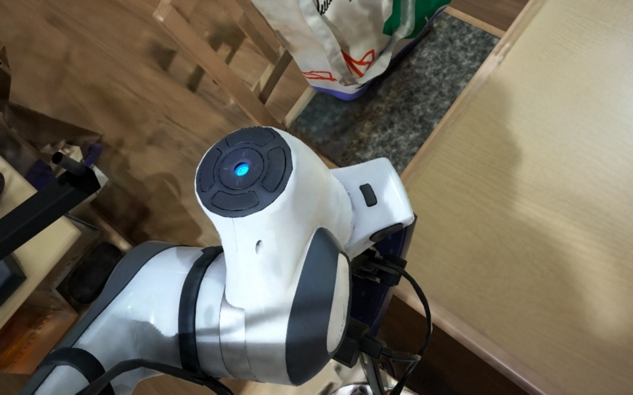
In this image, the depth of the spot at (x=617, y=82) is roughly 0.859 m.
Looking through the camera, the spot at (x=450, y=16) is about 1.352 m away.
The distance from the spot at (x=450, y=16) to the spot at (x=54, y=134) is 1.275 m.
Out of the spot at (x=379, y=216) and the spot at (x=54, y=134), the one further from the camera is the spot at (x=54, y=134).
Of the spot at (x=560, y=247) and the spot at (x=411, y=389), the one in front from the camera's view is the spot at (x=560, y=247).
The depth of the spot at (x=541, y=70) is 0.897 m.
